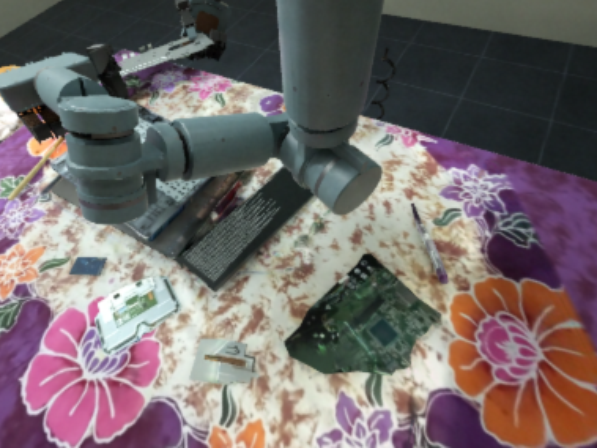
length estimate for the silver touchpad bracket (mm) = 121
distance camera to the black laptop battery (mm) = 546
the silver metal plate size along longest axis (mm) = 80
